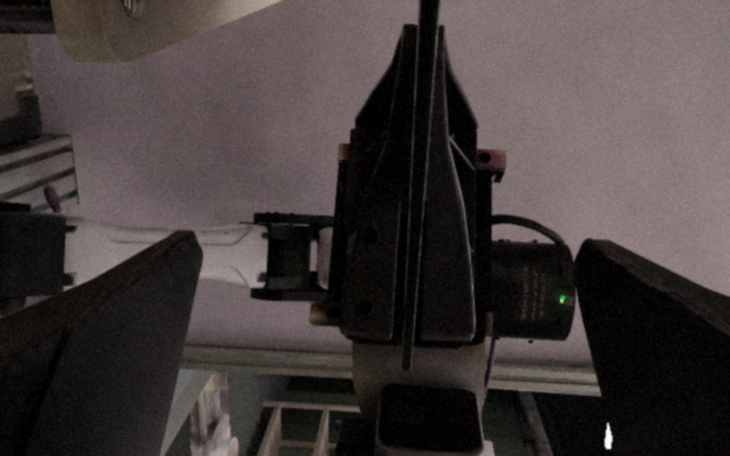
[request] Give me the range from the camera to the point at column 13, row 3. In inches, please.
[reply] 7.4 inches
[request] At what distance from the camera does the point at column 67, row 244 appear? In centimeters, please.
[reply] 50.0 centimeters
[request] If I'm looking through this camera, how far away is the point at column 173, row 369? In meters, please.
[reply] 0.135 meters
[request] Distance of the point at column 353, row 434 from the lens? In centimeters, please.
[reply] 25.9 centimeters
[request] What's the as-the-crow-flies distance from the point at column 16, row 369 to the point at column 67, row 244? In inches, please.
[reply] 18.3 inches
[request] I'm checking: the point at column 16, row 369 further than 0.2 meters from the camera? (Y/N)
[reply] N
